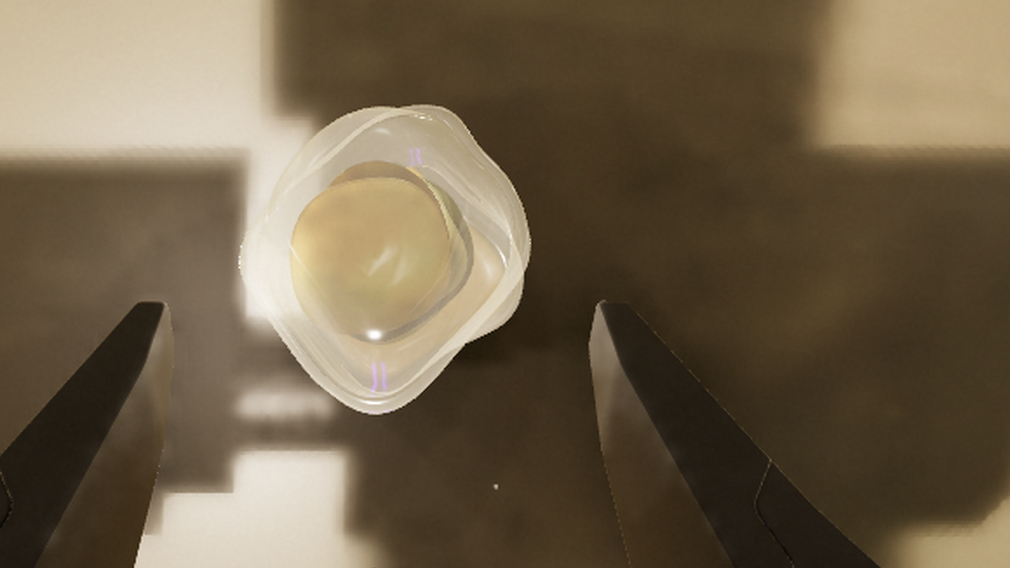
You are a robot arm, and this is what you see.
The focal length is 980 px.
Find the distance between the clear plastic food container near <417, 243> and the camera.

roughly 14.4 centimeters

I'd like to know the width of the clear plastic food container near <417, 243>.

roughly 4.4 centimeters

